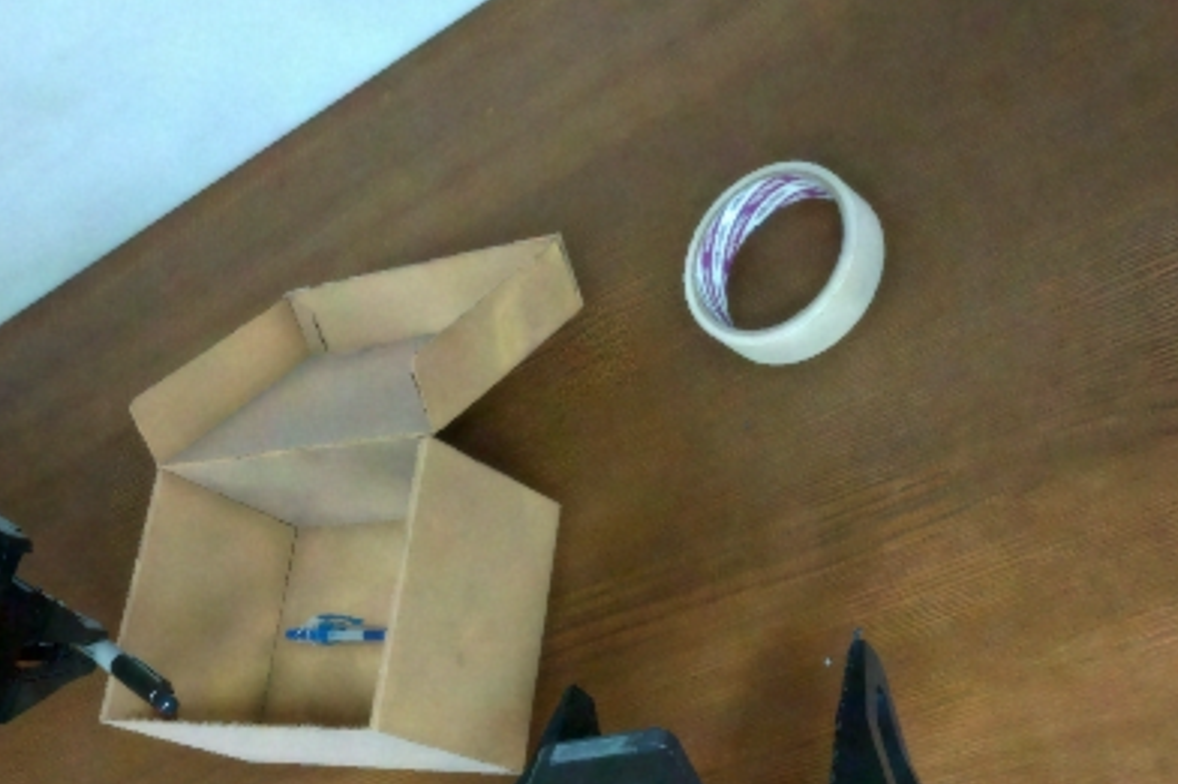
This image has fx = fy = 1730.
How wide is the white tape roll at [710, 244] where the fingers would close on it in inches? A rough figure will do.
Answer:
4 in
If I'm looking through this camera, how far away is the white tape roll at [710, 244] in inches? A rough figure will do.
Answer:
32 in
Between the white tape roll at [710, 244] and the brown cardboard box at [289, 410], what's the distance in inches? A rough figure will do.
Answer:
9 in
